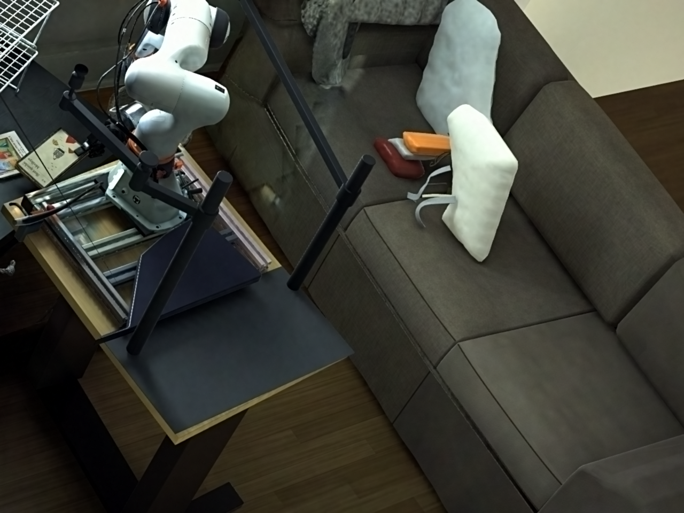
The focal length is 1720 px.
In terms of distance from the camera, does the white wire shelf rack at pixel (36, 52) exceed pixel (439, 96)?
A: No B: Yes

A

How much distance separates the camera from pixel (178, 241)?
A: 4.22 m B: 6.46 m

A

From where this photo was taken, how far away is pixel (107, 510)?
A: 4.51 m B: 7.10 m C: 11.19 m

A

